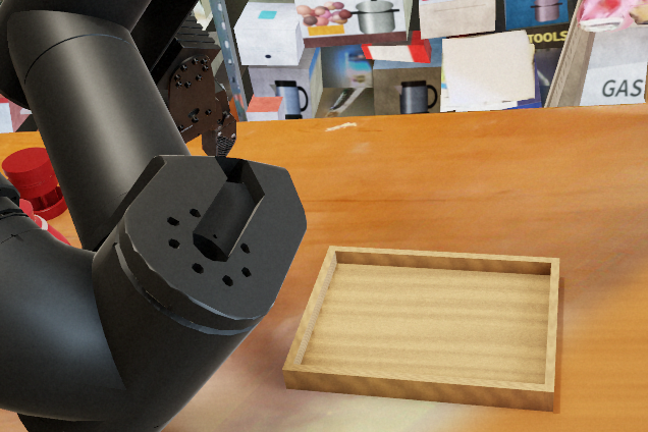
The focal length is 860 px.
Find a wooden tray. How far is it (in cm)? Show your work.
Location: (351, 380)
Endpoints: (283, 375), (543, 397)
Apparent size = √((543 - 283)² + (397 - 375)²) = 261 px
Actual size ≈ 23.1 cm
Depth = focal length · actual size / apparent size = 860 · 23.1 / 261 = 76.1 cm
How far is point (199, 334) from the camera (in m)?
0.360
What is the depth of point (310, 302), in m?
0.843
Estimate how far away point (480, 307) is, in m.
0.843
